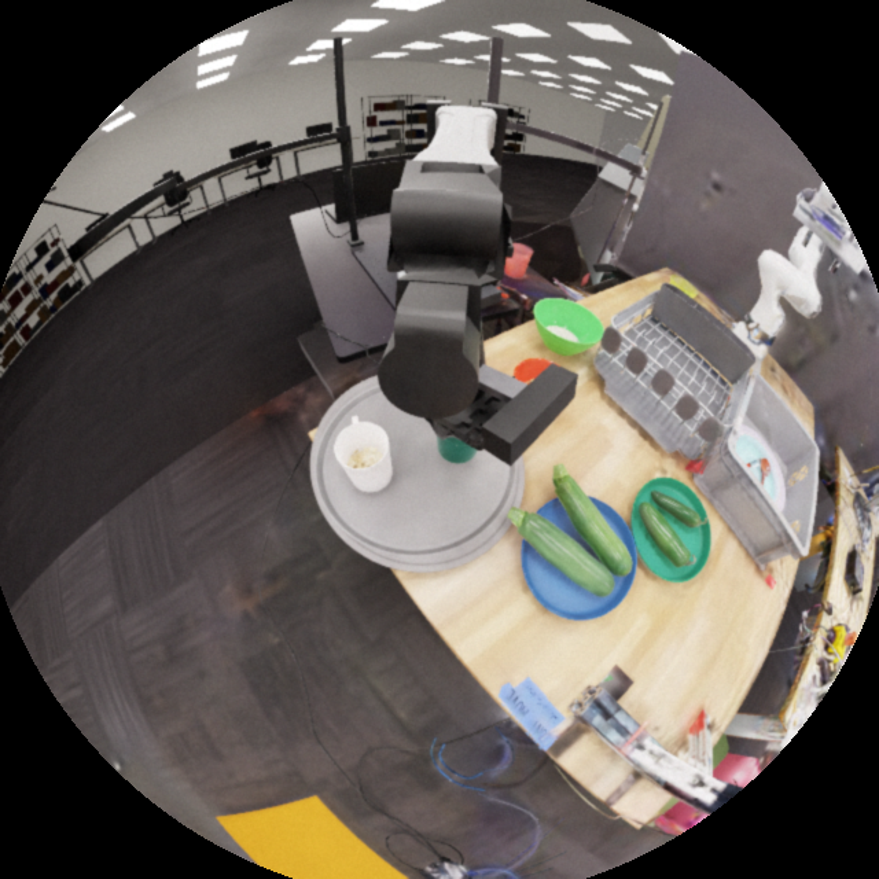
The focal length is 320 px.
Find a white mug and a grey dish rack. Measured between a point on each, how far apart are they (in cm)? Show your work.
White mug: pixel (383, 469), depth ≈ 41.8 cm
Grey dish rack: pixel (669, 387), depth ≈ 44.4 cm
Gap in the image plane ≈ 48.5 cm
Depth gap = 44.4 − 41.8 = 2.6 cm
Distance = √(gap in the image plane² + depth gap²) = √(48.5² + 2.6²) = 48.6 cm
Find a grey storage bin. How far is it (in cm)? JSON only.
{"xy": [794, 451], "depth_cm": 45.7}
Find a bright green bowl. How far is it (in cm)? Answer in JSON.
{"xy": [572, 311], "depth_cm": 64.7}
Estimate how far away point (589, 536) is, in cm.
39.1
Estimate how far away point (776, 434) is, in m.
0.499
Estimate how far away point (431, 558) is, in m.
0.403
